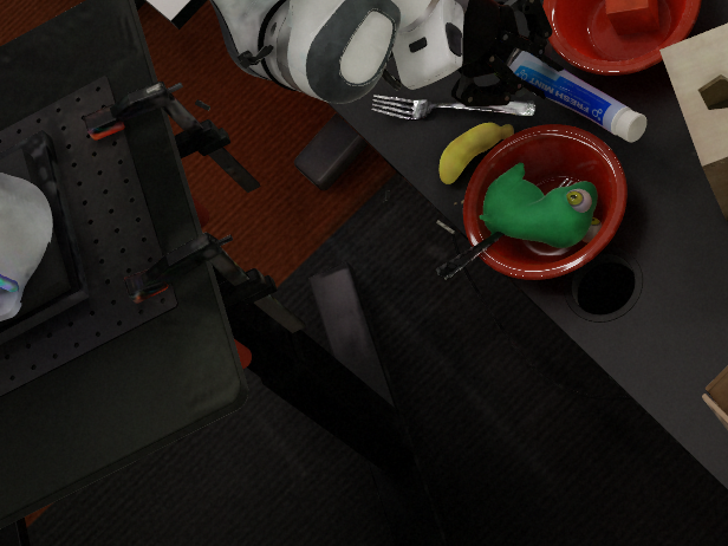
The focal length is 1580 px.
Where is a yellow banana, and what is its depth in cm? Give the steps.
Location: (448, 175)
Opposite edges: (439, 172), (498, 125)
Size in the image = √((498 − 439)² + (172 − 125)²) = 75 px
Actual size ≈ 8.3 cm
Distance from the camera = focal length × actual size ÷ size in the image = 1580 × 8.3 ÷ 75 = 174.9 cm
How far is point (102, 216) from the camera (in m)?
1.63
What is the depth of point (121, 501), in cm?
255.1
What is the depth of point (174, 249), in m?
1.55
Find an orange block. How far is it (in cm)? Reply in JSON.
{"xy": [631, 17], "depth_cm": 172.4}
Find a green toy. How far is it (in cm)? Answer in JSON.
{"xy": [563, 214], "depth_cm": 160.8}
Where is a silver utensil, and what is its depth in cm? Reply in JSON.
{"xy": [417, 115], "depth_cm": 179.8}
